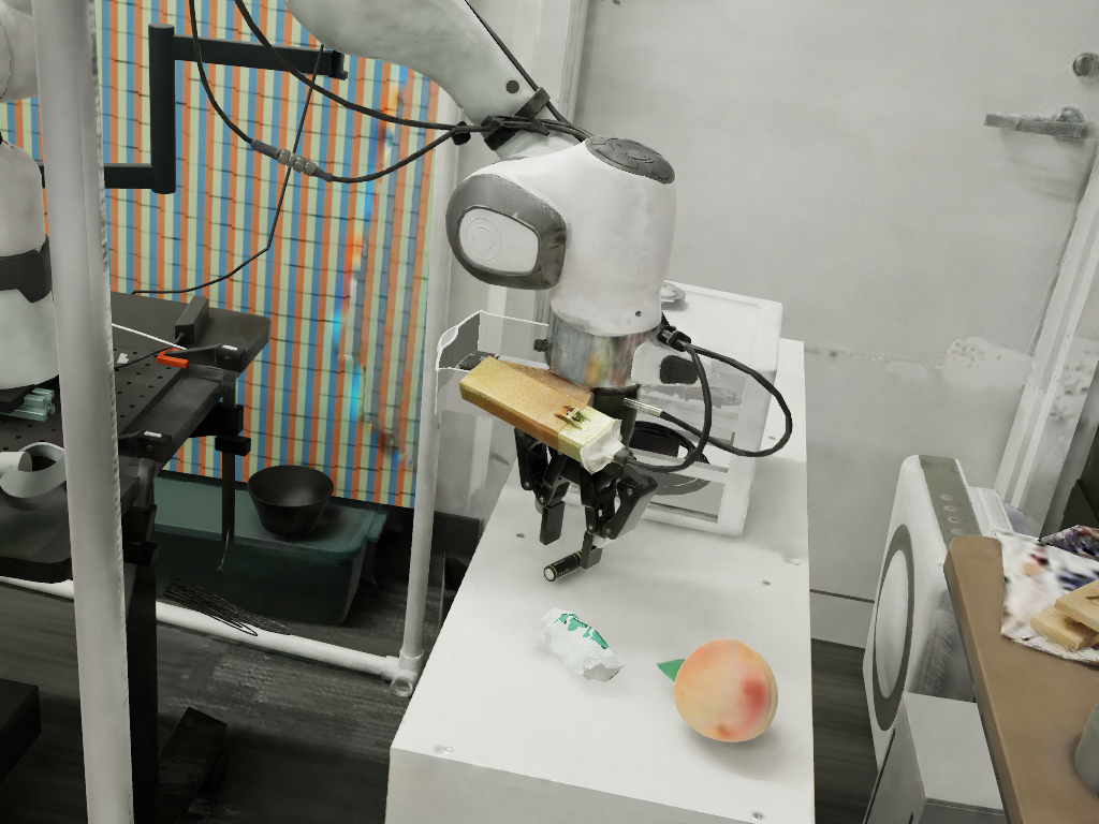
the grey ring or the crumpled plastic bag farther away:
The grey ring
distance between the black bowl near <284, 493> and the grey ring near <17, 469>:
1146 mm
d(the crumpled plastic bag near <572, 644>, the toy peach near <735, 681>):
147 mm
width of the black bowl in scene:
131 mm
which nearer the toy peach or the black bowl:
The toy peach
